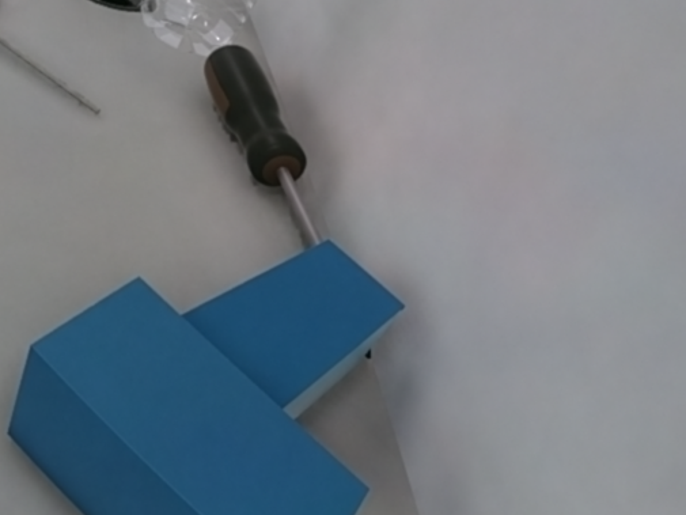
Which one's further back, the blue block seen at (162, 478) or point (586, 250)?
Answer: Point (586, 250) sits farther back.
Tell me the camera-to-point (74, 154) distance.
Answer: It's 24.6 centimetres away.
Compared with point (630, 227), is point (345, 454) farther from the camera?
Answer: yes
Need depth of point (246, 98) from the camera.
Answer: Estimated at 30.5 centimetres.
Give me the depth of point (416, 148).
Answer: It's about 26.4 centimetres away.
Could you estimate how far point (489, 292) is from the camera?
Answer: Around 21.2 centimetres.
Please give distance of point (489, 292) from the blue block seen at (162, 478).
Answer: roughly 12.9 centimetres
